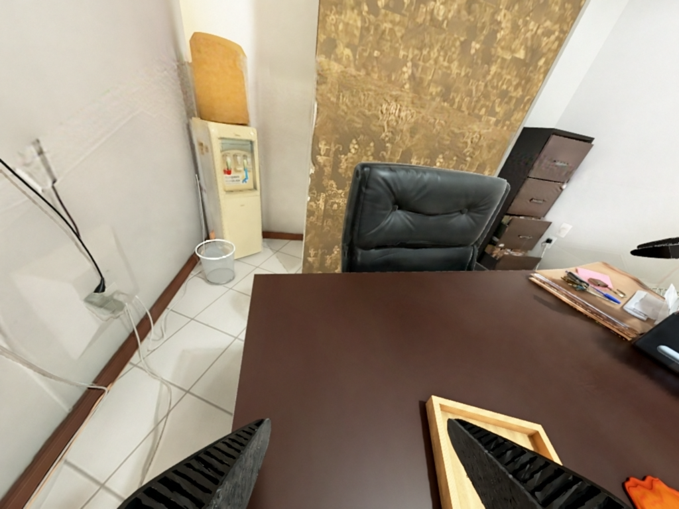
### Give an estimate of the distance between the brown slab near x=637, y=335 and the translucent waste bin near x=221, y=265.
Roughly 1791 mm.

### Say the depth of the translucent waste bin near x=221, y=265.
Estimated at 1451 mm.

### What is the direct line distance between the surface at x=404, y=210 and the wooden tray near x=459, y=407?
~453 mm

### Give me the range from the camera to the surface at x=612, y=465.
Roughly 289 mm from the viewpoint.

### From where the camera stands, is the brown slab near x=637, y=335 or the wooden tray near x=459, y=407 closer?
The wooden tray, it seems.

